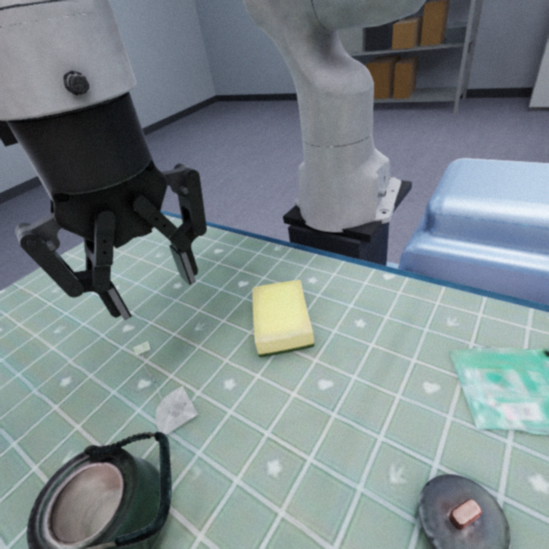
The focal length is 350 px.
Question: Depth estimate for the spot at pixel (302, 167), please. Roughly is fine.
Answer: Estimated at 61 centimeters.

Question: Depth estimate for the tea bag located at (178, 408), please. Roughly is fine.
Answer: Estimated at 37 centimeters.

Question: Depth estimate for the yellow sponge located at (278, 326), please. Roughly is fine.
Answer: Estimated at 42 centimeters.

Question: Depth estimate for the dark pot located at (103, 480), please. Roughly is fine.
Answer: Estimated at 30 centimeters.

Question: Depth estimate for the spot at pixel (274, 27), please. Roughly is fine.
Answer: Estimated at 47 centimeters.

Question: Depth estimate for the spot at pixel (318, 386), please. Roughly is fine.
Answer: Estimated at 38 centimeters.

Question: closer one? the spot at pixel (124, 458) / the spot at pixel (501, 205)
Answer: The spot at pixel (124, 458), it seems.

Question: Give me the depth of the spot at pixel (321, 87). Roughly is fine.
Answer: That's 48 centimeters.

